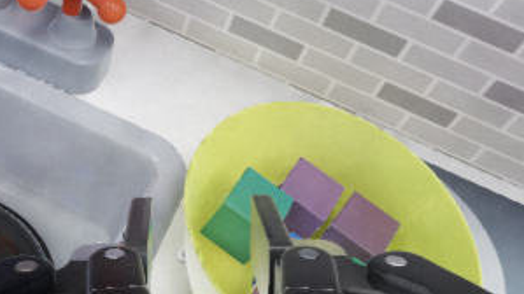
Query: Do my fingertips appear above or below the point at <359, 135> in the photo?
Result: In the photo, the fingertips are below the point at <359, 135>.
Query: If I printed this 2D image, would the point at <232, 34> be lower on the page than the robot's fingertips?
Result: No.
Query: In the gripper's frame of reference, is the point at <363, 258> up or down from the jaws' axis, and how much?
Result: About 1.5 inches down.
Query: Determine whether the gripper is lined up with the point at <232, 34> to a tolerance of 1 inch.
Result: no
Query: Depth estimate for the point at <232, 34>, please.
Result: About 13.1 inches from the camera.
